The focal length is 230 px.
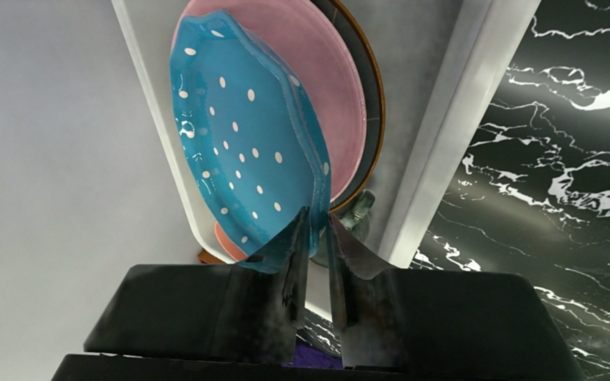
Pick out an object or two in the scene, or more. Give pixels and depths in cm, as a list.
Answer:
- blue dotted plate [279, 148]: 15.4 cm

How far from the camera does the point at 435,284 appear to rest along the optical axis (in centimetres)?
3.0

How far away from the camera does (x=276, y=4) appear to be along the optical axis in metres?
0.17

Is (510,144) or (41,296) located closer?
(510,144)

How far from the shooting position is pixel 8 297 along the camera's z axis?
0.31 m

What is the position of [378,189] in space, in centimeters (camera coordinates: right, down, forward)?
(10.1, -0.2, 31.5)

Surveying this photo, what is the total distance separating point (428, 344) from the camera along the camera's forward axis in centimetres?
2.6

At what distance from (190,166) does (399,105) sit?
239 mm

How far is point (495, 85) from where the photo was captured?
11.4 cm

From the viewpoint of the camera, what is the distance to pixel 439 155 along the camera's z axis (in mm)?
141

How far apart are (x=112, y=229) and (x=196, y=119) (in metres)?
0.31

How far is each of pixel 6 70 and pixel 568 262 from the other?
2.015 feet

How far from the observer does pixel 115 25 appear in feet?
0.93

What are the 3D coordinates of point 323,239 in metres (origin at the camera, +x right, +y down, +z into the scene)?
(0.029, 0.078, 0.367)

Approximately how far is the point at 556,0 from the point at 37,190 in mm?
549

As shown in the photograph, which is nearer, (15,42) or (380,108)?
(380,108)

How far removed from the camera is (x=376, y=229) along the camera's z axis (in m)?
0.35

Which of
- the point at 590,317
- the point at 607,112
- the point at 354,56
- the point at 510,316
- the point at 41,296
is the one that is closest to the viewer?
the point at 510,316
